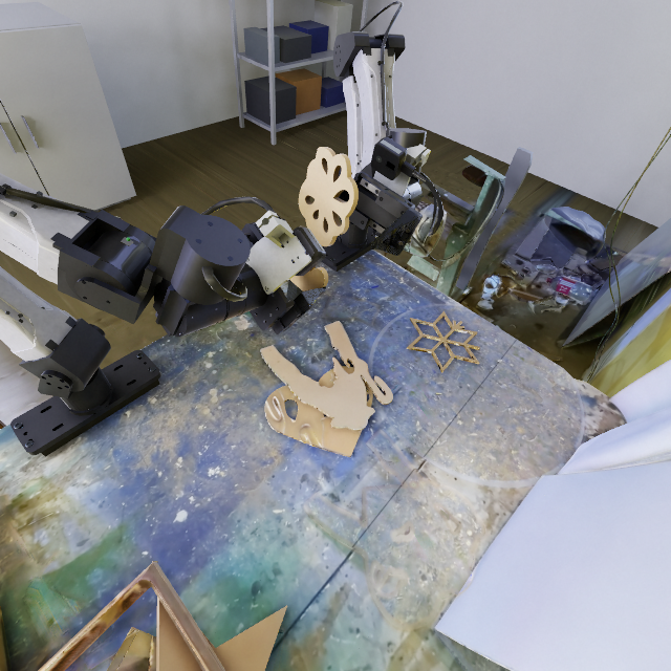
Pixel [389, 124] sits 661 millimeters from the camera.
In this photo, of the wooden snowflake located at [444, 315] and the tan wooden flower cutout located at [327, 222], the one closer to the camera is the tan wooden flower cutout.
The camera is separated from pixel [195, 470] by 560 millimeters.
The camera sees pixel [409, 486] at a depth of 574 millimeters.
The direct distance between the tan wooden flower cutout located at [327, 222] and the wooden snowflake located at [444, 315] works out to 430 millimeters.
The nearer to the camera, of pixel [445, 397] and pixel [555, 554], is pixel [555, 554].
